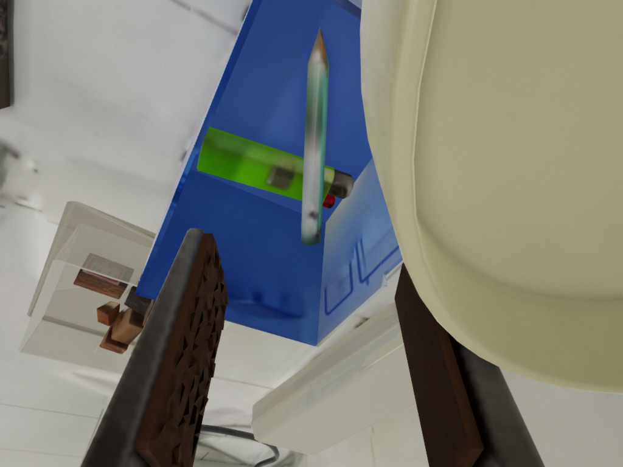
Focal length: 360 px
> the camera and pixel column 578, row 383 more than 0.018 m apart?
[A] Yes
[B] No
[A] Yes
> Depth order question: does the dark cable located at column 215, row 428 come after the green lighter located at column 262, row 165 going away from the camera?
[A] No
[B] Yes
[B] Yes
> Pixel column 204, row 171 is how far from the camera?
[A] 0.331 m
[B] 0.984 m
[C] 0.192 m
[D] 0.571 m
[C] 0.192 m
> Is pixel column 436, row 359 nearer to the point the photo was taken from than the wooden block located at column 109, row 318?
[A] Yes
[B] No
[A] Yes
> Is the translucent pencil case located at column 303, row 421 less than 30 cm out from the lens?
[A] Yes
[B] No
[B] No
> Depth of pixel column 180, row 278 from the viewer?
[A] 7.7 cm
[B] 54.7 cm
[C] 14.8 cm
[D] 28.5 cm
[A] 7.7 cm
